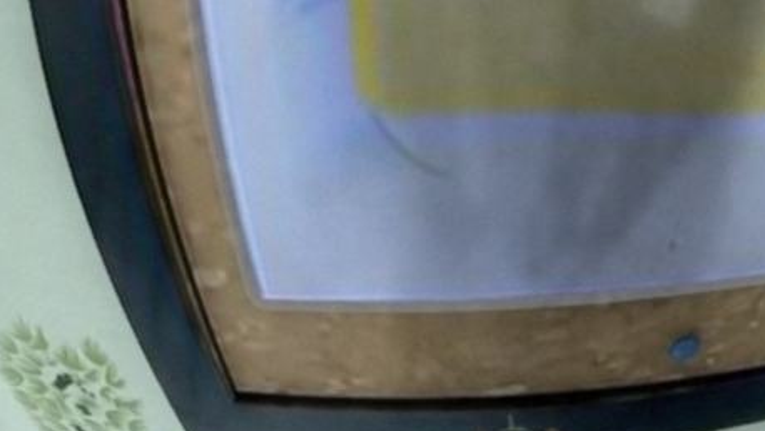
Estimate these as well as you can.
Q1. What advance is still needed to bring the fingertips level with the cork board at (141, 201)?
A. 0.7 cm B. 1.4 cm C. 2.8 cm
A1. C

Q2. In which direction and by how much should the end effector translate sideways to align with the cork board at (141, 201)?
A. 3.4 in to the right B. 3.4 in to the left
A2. B

